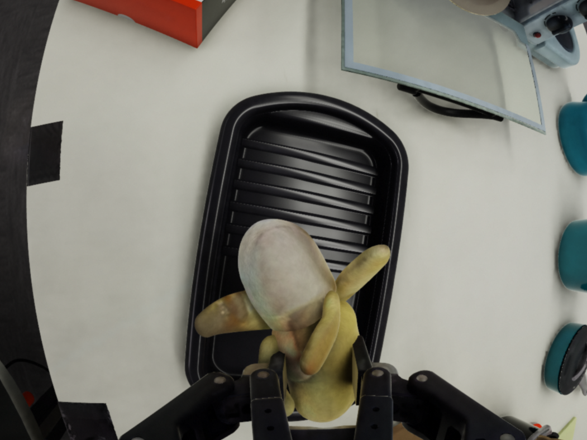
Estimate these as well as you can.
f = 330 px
To land the fingertips on the teal pot at (585, 246), translate the gripper 35.1 cm to the right, 2.3 cm up and 15.1 cm forward.
